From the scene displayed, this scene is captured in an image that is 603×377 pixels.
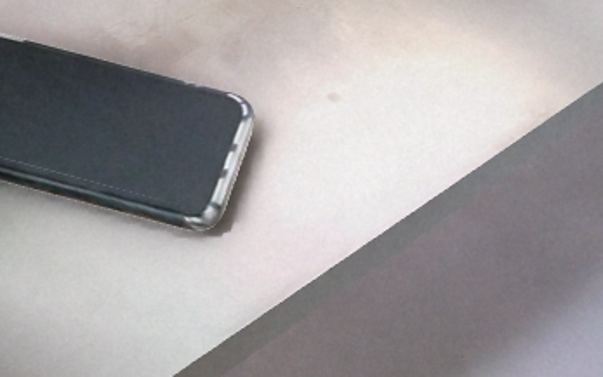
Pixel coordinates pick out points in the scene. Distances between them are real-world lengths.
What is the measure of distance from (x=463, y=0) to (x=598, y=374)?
0.183 m

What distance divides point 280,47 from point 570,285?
19.0cm

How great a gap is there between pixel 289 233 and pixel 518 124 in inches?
4.69

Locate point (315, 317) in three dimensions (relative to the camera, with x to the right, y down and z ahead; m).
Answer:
(0.006, 0.059, 0.484)

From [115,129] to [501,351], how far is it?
21.1 cm

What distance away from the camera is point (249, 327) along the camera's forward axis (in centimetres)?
35.7

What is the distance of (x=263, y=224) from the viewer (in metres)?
0.384

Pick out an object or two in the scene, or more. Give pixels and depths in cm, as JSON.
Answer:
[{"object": "black phone", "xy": [172, 127], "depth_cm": 39.4}]

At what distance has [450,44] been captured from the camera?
47.1cm

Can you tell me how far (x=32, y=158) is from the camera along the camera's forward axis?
0.373 m

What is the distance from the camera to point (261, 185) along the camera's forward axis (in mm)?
397

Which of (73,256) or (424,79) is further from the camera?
(424,79)

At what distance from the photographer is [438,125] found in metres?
0.434

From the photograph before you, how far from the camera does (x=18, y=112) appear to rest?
1.270 ft

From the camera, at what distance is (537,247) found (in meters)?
0.534

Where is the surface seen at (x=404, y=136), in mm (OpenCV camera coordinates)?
(41, -21, 427)
